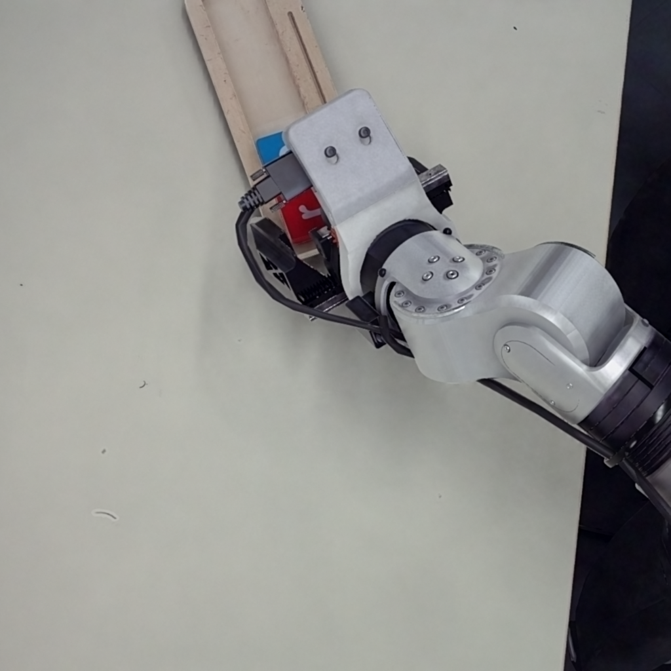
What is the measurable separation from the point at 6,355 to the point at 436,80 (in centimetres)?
28.9

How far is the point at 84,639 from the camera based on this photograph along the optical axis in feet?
3.906

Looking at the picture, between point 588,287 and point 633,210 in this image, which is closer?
point 588,287

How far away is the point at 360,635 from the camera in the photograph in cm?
118.9

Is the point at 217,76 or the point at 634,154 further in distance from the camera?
the point at 634,154

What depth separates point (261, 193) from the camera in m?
1.141

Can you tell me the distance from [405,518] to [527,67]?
10.94 inches

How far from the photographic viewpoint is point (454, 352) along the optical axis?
1.096m

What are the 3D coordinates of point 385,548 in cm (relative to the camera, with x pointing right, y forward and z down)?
(2.6, 120.7, 11.1)

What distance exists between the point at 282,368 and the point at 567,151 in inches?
8.07

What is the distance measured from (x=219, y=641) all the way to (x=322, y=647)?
5.3cm

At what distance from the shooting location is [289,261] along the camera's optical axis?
47.25 inches

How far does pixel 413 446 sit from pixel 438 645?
0.358 feet

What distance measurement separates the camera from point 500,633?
1189 millimetres

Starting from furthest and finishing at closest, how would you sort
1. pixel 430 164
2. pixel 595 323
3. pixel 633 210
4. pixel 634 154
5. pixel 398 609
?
pixel 634 154 → pixel 633 210 → pixel 430 164 → pixel 398 609 → pixel 595 323

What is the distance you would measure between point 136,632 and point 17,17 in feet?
1.223

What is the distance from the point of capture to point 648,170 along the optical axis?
2.145 metres

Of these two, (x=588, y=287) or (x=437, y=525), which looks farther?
(x=437, y=525)

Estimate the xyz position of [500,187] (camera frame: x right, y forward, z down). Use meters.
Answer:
(0.092, 1.285, -0.082)

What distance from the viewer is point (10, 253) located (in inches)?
50.15

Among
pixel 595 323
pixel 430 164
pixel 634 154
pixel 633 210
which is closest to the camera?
pixel 595 323

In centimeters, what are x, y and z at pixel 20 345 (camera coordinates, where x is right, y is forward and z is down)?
(-17.1, 125.3, 0.6)

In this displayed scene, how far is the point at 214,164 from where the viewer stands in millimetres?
1293
